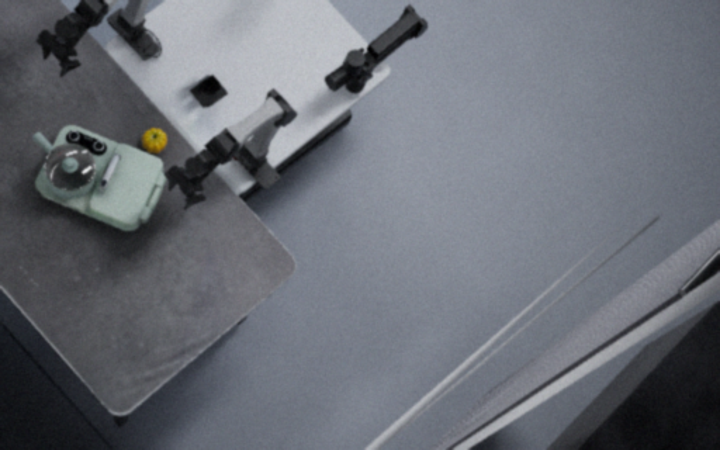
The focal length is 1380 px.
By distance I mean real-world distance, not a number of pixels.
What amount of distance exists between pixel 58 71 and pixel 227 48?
22.44 inches

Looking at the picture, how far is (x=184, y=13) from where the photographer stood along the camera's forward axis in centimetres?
473.0

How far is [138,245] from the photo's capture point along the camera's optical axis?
445.4 cm

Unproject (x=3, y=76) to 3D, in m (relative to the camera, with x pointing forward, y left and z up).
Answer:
(4.550, 1.174, 0.489)

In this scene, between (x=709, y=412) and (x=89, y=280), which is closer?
(x=89, y=280)

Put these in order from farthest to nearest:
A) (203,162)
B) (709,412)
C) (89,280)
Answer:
(709,412) → (89,280) → (203,162)

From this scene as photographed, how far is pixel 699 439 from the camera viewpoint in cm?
464.9

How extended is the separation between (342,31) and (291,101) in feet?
1.063

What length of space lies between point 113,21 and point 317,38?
2.282ft

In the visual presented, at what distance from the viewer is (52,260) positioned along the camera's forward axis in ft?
14.395

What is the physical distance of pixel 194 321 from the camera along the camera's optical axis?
4410 millimetres

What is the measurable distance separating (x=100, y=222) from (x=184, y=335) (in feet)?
1.506

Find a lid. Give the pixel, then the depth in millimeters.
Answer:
[65,159], 4329 millimeters

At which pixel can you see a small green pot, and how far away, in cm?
(87, 187), 437.6 cm

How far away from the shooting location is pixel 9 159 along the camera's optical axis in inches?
175.81

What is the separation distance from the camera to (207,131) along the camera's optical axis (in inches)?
181.69

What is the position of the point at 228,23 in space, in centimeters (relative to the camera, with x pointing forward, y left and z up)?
(474.4, 45.2, 69.3)

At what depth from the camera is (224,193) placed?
14.970 feet

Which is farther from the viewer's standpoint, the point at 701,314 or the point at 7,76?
the point at 701,314
